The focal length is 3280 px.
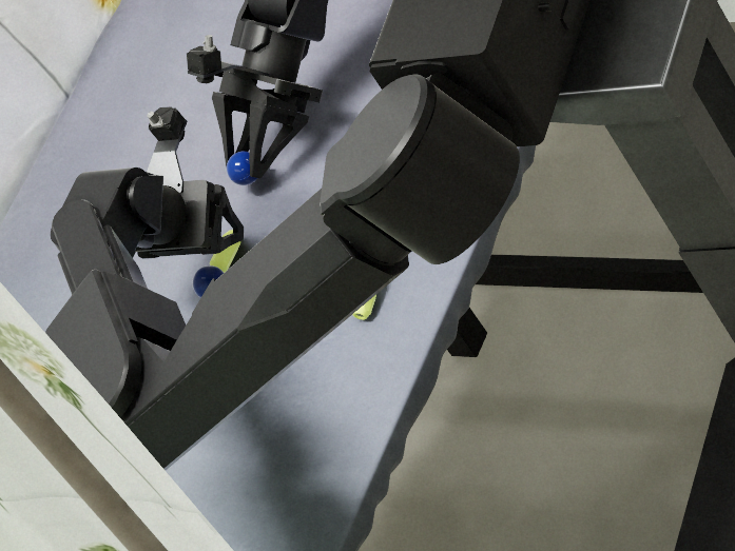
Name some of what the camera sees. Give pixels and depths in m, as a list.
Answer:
- blue ball (238, 164): 3.282 m

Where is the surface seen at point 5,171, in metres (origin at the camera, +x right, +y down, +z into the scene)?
(-0.388, -0.112, 3.523)

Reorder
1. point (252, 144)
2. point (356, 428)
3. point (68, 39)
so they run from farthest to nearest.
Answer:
point (68, 39)
point (252, 144)
point (356, 428)

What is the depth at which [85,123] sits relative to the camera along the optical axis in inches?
138.27

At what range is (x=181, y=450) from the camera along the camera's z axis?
111.80 inches

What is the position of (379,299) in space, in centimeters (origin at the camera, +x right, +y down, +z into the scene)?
(1.1, 2.3, 313.3)

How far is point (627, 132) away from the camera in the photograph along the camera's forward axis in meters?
2.770

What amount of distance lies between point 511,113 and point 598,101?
8.5 cm

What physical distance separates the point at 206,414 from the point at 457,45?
399 millimetres

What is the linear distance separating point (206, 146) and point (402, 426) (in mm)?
497

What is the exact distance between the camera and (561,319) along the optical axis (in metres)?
4.070

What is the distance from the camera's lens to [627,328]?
400.9 cm

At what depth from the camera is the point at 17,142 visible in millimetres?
3524

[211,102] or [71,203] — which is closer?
[71,203]

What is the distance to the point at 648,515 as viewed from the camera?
149.91 inches

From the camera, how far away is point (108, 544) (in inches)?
101.58

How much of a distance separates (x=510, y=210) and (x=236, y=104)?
993 mm
